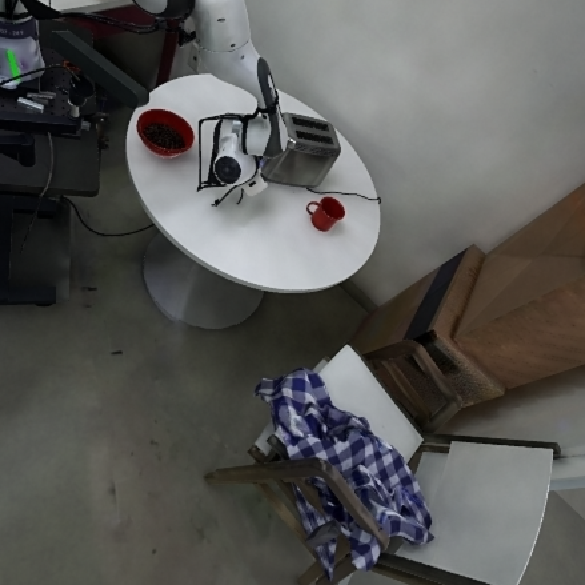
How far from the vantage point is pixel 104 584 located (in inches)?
54.04

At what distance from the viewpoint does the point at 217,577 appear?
59.62 inches

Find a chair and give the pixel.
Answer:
(471,507)

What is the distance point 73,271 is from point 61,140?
2.834ft

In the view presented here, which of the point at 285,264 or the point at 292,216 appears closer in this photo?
the point at 285,264

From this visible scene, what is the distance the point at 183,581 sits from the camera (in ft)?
4.809

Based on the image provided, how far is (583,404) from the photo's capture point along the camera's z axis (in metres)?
1.283

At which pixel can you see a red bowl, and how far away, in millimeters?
(161,117), 1277 millimeters

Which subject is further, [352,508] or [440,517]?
[440,517]

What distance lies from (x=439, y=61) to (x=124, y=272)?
148.5cm

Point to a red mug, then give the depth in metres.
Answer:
[332,213], 1.438 metres

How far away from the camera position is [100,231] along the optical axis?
188.9 centimetres

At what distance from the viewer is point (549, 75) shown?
4.264 feet

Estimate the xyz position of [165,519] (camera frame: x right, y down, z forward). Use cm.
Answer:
(-44.4, 78.9, 152.1)

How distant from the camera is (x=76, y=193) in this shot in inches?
39.00

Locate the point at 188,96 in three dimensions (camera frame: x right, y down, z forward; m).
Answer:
(-0.359, -0.678, 1.437)

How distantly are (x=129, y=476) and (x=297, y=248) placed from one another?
1.003 m

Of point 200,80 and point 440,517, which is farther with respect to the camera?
point 200,80

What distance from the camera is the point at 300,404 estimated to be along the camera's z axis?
1.254 metres

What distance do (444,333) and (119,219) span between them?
1.489 metres
